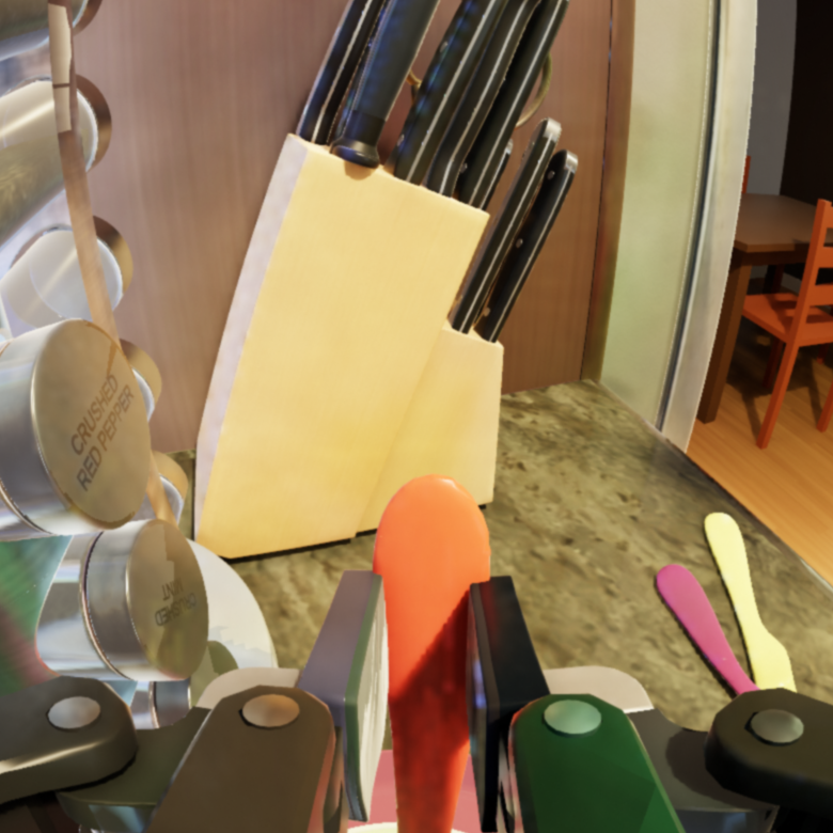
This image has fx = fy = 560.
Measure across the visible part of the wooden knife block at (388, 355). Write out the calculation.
Real size ≈ 15.3 cm
Opposite edges: (221, 343), (502, 364)
Size in the image = √((502 − 221)² + (364 − 343)²) = 282 px
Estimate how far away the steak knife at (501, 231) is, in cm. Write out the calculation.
Real size ≈ 11.4 cm
Opposite edges: (457, 330), (553, 119)
Size in the image = √((553 − 457)² + (330 − 119)²) = 232 px
Distance = focal length × real size ÷ size in the image = 560 × 11.4 ÷ 232 = 27.5 cm
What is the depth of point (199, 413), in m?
0.38
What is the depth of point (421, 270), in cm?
25.3
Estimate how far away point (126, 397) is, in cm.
11.1
